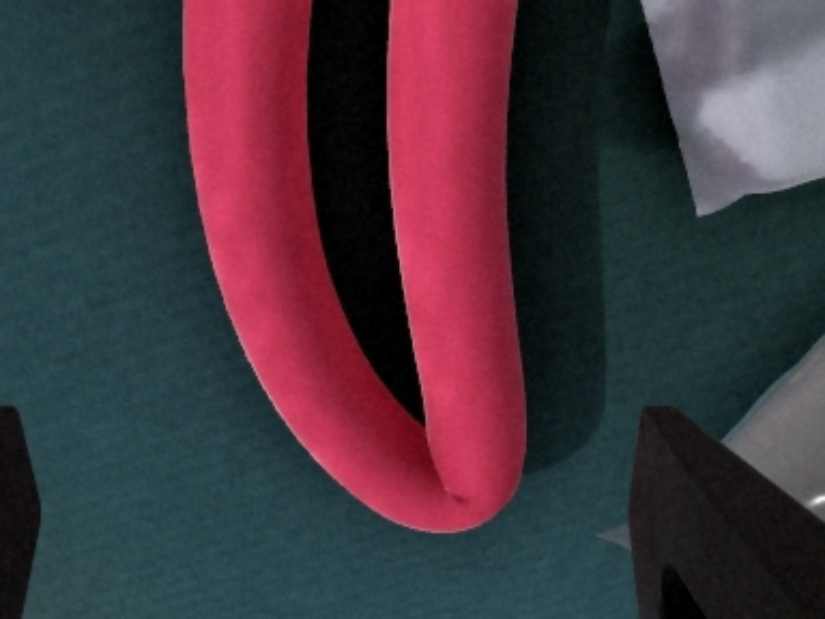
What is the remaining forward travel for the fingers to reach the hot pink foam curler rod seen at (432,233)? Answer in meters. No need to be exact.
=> around 0.04 m
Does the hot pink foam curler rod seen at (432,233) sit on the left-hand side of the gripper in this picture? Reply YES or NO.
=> NO
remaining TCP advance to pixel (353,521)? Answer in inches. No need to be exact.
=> around 2 in
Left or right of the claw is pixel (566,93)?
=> right
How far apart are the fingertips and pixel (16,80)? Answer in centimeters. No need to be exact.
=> around 7 cm
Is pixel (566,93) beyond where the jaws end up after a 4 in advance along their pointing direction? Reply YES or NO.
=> NO
